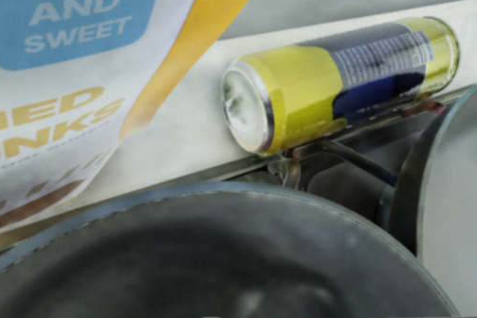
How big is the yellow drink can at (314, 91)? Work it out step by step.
Actual span: about 15.7 cm
Opposite edges: (224, 112), (461, 58)
Span in the image = sqrt((461 - 224)^2 + (112 - 58)^2) = 243 px
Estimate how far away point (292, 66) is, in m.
0.19
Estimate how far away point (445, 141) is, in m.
0.22
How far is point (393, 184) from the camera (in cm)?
22.6
